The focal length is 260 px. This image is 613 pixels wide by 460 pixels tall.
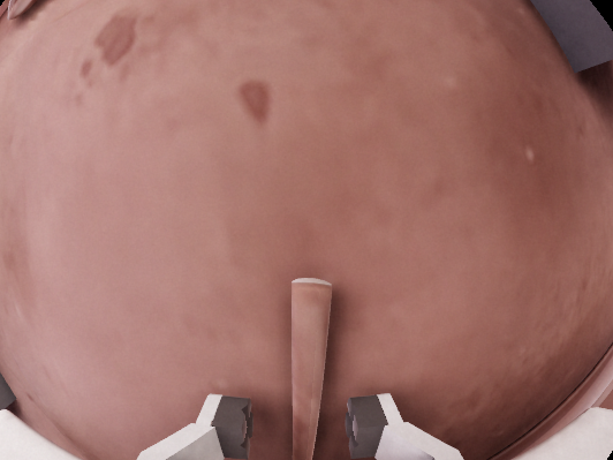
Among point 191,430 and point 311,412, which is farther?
point 311,412

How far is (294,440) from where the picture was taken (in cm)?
7.9

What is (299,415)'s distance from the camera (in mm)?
75

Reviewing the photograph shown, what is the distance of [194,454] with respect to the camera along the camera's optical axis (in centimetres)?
4.9

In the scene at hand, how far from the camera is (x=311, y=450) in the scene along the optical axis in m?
0.079

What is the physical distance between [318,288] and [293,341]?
1.9 cm

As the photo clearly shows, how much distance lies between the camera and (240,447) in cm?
6.0

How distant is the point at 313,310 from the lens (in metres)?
0.070

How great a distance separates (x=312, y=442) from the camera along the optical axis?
78 mm

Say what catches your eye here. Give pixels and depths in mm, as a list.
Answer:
- short brown wooden stick (303, 300): 70 mm

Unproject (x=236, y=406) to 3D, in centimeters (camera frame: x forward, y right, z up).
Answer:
(6.8, -2.2, -5.6)

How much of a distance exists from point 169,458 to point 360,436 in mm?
55

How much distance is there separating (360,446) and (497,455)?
114mm

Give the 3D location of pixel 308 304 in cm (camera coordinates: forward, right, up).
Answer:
(7.0, 0.1, -2.1)

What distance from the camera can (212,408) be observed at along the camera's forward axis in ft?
0.215
